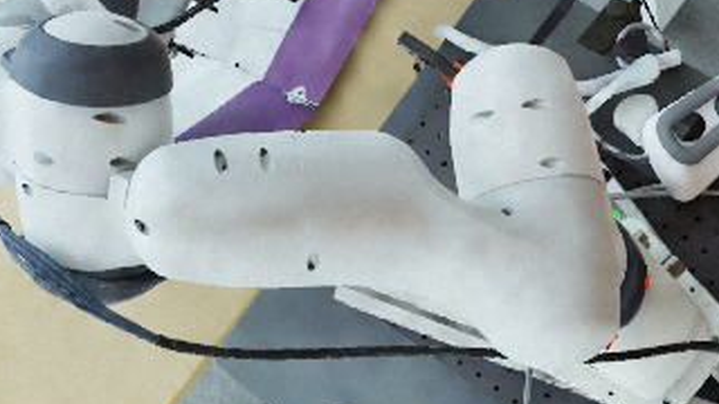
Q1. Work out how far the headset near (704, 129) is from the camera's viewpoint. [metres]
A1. 1.18

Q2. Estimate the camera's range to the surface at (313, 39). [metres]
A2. 1.55

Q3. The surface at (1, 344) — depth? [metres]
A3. 1.58

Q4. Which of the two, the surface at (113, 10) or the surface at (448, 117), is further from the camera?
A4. surface at (448, 117)

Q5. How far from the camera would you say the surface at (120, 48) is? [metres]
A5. 0.78

